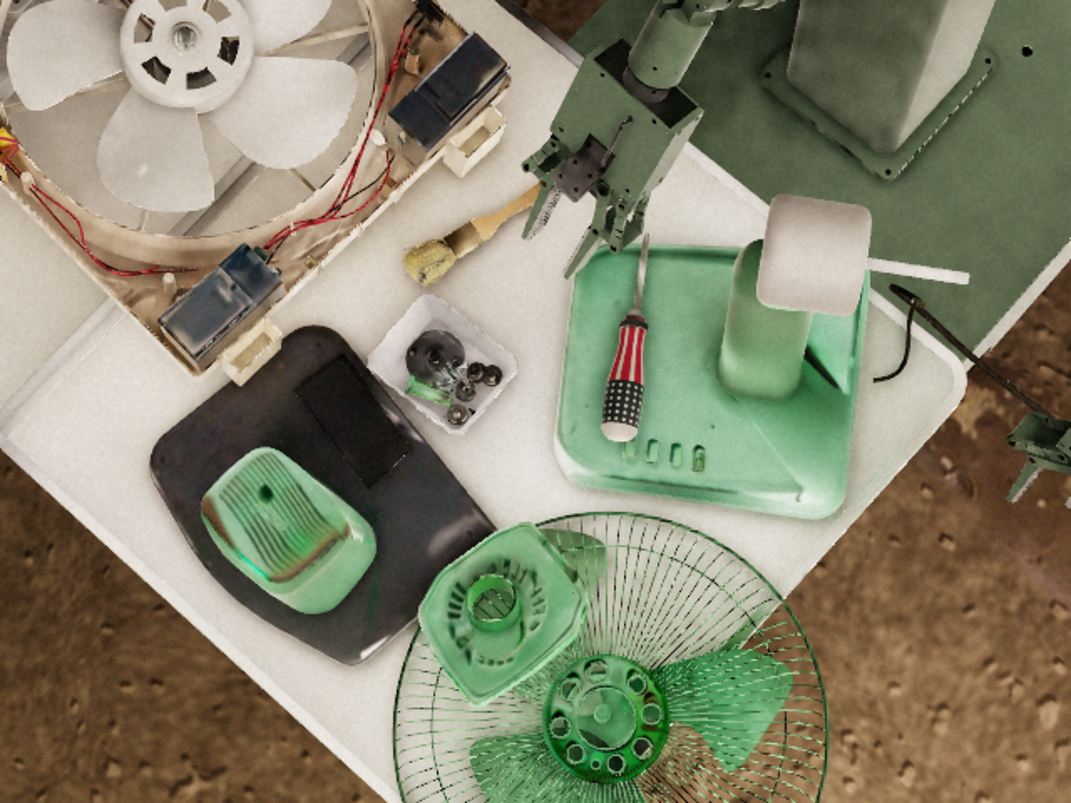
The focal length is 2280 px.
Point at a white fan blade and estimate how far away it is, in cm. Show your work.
Pixel: (82, 35)
Opposite edges: (181, 6), (181, 212)
Span in pixels = 212 − 6 = 206 px
Physical span ≈ 17.5 cm
Distance = focal length × physical span ÷ span in pixels = 2280 × 17.5 ÷ 206 = 193.7 cm
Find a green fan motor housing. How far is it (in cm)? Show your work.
Pixel: (310, 529)
Opposite edges: (249, 578), (322, 486)
Span in pixels = √((322 − 249)² + (578 − 486)²) = 117 px
Physical span ≈ 9.3 cm
Distance = focal length × physical span ÷ span in pixels = 2280 × 9.3 ÷ 117 = 181.2 cm
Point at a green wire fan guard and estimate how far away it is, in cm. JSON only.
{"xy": [623, 668], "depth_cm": 184.9}
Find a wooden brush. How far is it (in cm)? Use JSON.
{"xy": [420, 256], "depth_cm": 198.2}
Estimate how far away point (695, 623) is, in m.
1.918
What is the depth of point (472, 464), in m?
1.960
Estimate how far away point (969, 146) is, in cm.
239.6
